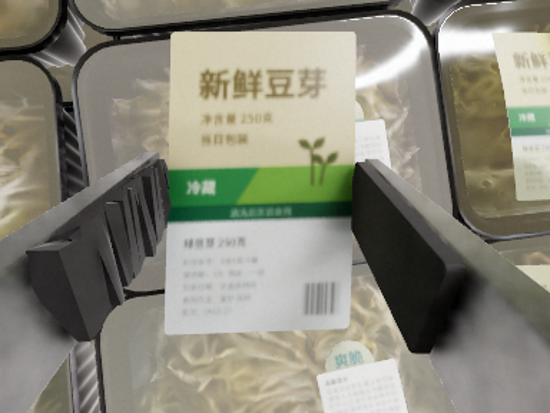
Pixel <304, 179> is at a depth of 83 mm.
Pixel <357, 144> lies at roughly 140 mm from the camera.
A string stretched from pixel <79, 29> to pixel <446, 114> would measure 225 mm.
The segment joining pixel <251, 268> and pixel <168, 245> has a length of 25 mm.
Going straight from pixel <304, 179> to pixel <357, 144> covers 70 mm.
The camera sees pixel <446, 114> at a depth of 147 mm.
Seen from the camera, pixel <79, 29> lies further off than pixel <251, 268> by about 93 mm.
